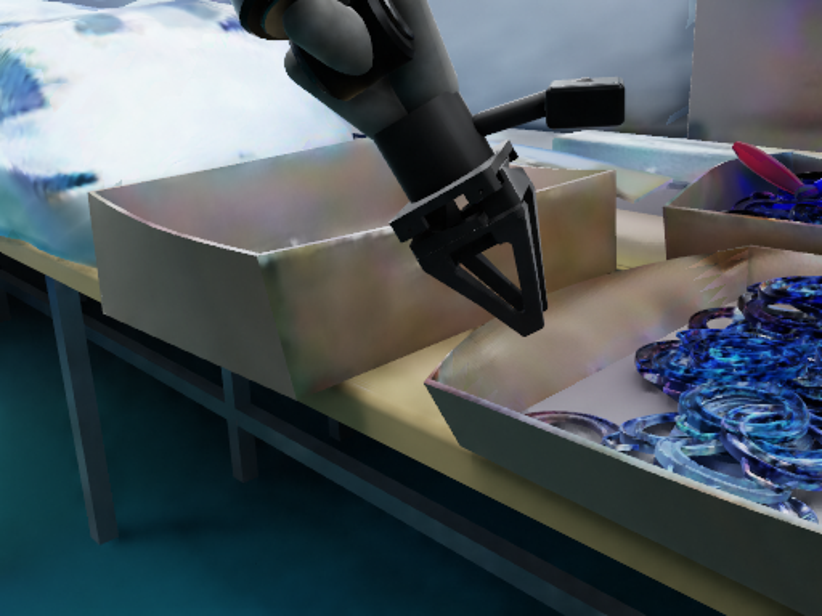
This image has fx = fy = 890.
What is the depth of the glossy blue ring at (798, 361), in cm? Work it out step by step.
Actual size: about 7.3 cm
Edge pixels: (689, 358), (807, 358)
Size in pixels = 807 - 689 = 118 px
Distance from the camera = focal length * actual size / size in pixels = 890 * 7.3 / 118 = 55.1 cm
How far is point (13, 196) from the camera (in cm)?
98.4
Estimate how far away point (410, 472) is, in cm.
198.2
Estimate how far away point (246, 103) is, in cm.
99.8
